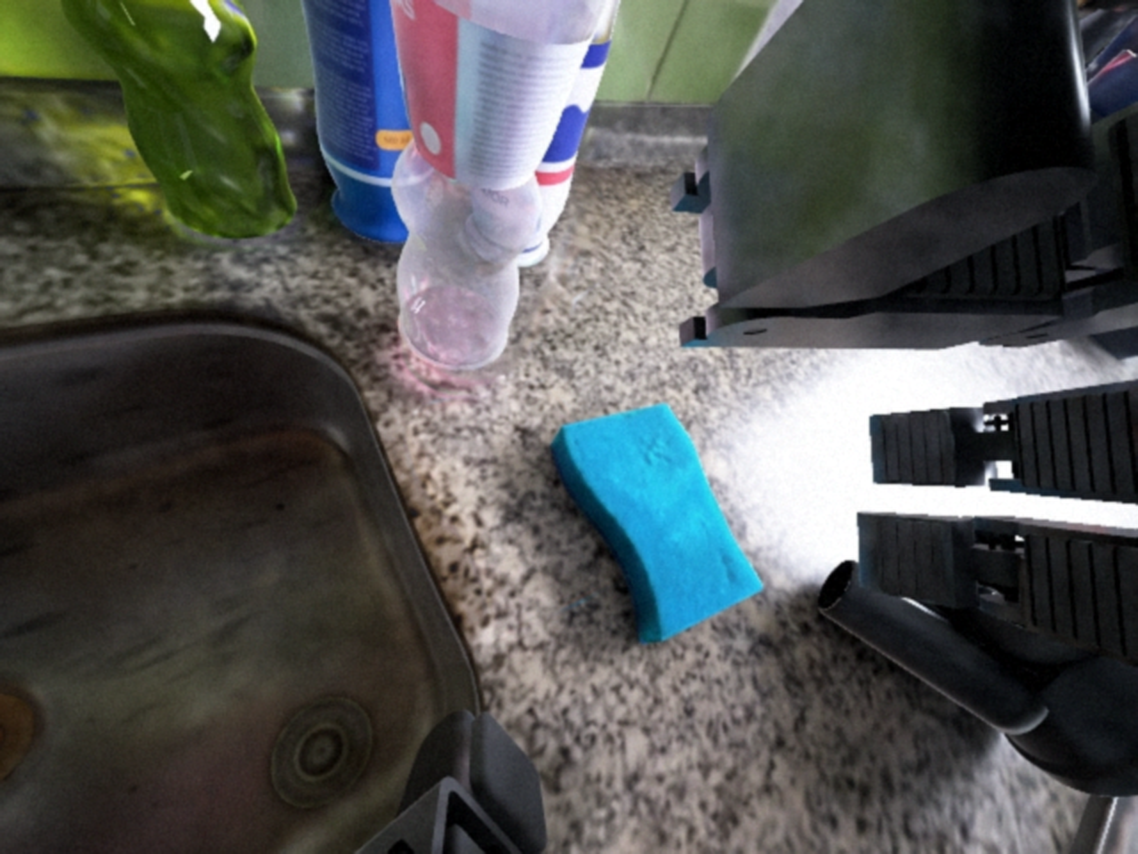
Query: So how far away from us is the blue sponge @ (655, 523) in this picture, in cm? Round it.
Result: 22
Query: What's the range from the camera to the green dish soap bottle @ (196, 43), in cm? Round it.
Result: 17
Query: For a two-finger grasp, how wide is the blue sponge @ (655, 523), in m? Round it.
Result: 0.07
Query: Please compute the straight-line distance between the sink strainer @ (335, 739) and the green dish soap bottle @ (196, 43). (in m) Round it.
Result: 0.35
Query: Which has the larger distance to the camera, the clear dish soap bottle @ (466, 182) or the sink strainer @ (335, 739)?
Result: sink strainer
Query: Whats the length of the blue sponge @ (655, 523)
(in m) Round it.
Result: 0.11
